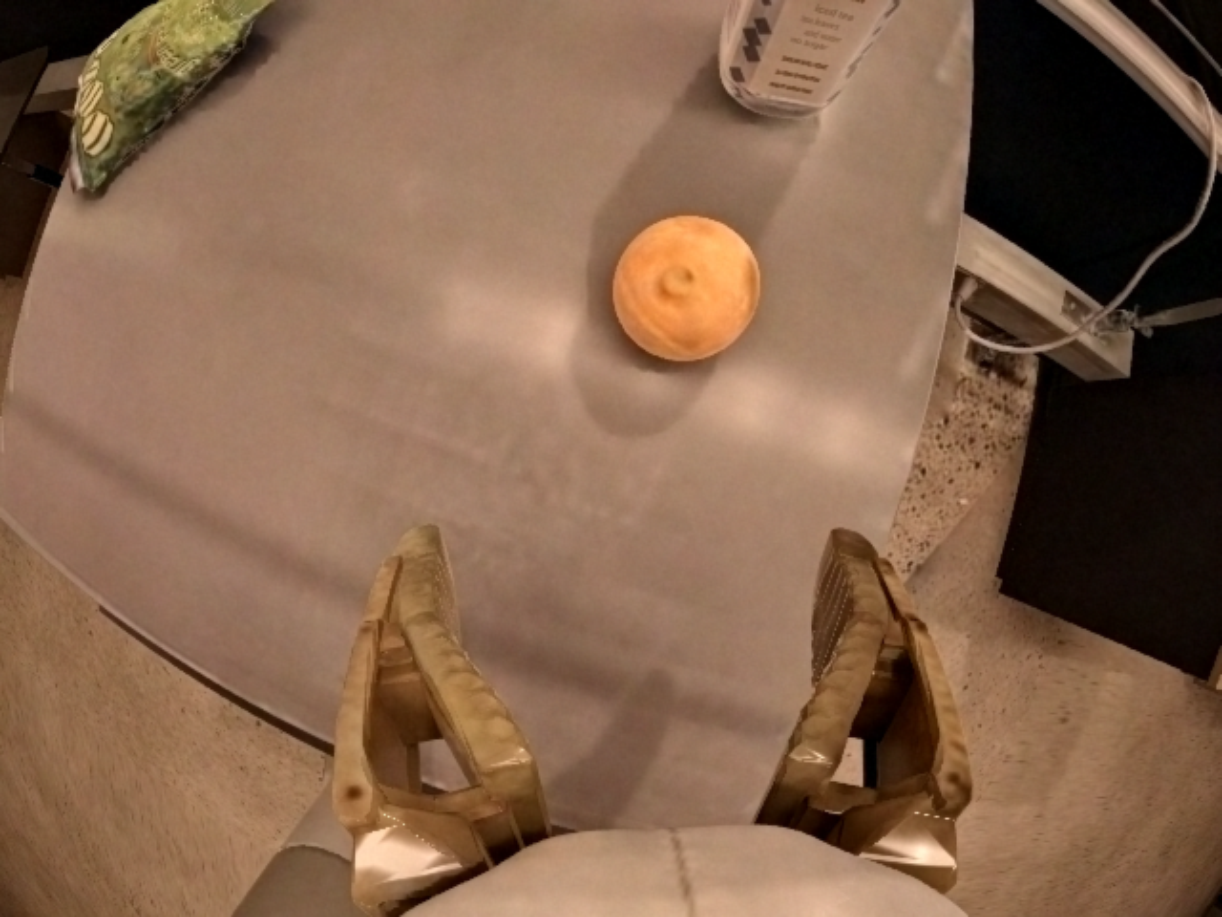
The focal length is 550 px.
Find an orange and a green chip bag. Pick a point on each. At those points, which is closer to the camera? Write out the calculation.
Orange: at (695, 266), depth: about 17.9 cm
Green chip bag: at (142, 102), depth: about 20.1 cm
Depths: 17.9 < 20.1
Answer: orange
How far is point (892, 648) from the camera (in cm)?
9.9
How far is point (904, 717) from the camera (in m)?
0.095
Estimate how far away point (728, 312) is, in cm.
18.7
